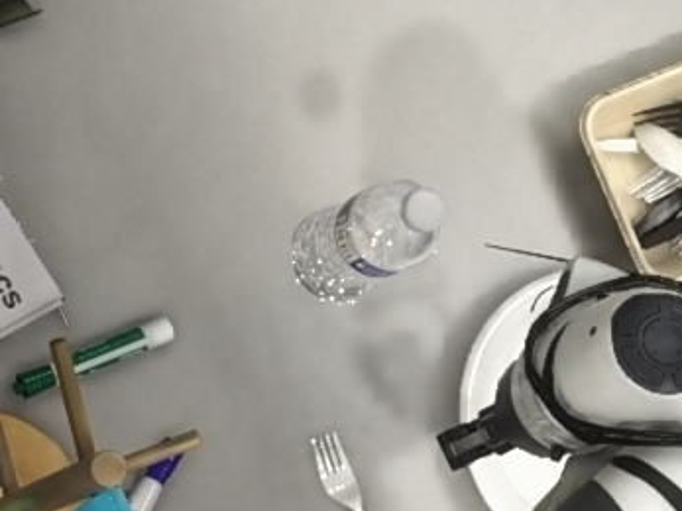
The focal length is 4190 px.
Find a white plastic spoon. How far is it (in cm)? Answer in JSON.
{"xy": [655, 146], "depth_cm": 313.7}
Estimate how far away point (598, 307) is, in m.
2.698
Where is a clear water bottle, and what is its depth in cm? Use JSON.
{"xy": [366, 227], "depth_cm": 288.9}
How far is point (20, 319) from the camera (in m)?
2.901
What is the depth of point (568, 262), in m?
2.836
